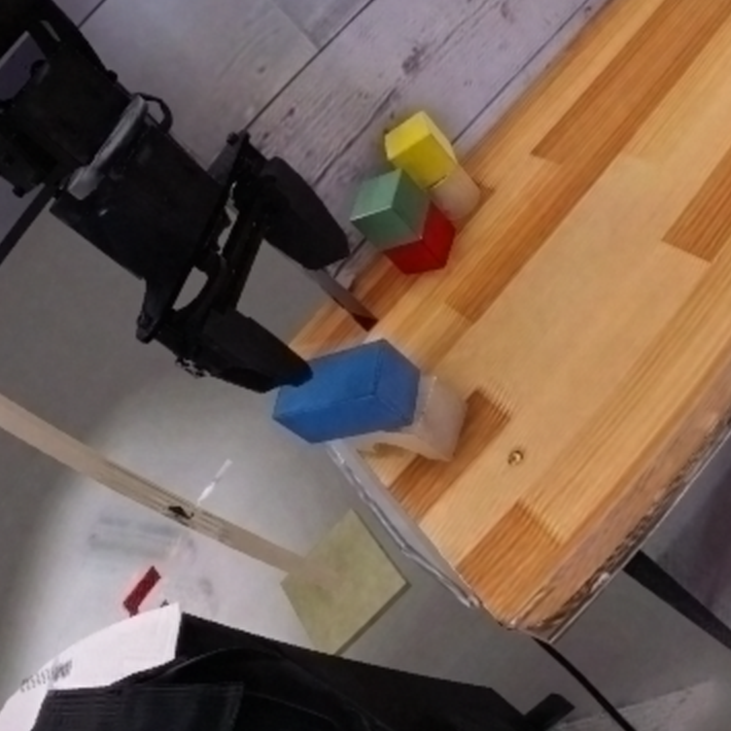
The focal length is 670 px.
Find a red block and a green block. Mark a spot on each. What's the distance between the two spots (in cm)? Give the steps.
Red block: at (421, 256), depth ≈ 37.3 cm
Green block: at (379, 204), depth ≈ 34.6 cm
Difference in the image plane ≈ 3.4 cm
Depth difference = 37.3 - 34.6 = 2.7 cm
Straight-line distance = √(difference in the image plane² + depth difference²) = √(3.4² + 2.7²) = 4.3 cm
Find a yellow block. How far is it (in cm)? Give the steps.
Position in the image: (435, 157)
Opposite edges: (401, 125), (438, 180)
Size in the image = √((438 - 401)² + (180 - 125)²) = 66 px
Real size ≈ 3.9 cm
Distance from the camera = focal length × real size / size in the image = 670 × 3.9 / 66 = 39.6 cm
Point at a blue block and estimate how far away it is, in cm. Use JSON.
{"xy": [346, 404], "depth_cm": 27.7}
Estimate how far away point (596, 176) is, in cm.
34.4
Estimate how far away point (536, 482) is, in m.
0.264
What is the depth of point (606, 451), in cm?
25.2
